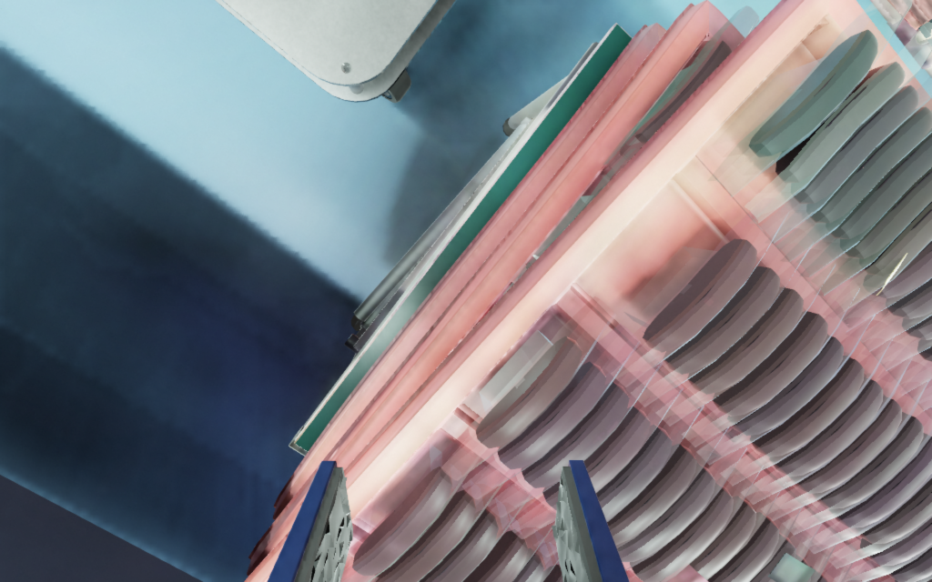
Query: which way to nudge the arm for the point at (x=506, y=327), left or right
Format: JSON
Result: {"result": "right"}
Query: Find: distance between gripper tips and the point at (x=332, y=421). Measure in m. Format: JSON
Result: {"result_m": 0.380}
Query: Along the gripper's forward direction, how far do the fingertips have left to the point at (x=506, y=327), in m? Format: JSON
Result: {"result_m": 0.170}
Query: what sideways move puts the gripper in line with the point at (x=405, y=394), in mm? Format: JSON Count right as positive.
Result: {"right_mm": -48}
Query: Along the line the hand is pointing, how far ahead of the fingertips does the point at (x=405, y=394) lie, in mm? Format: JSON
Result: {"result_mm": 215}
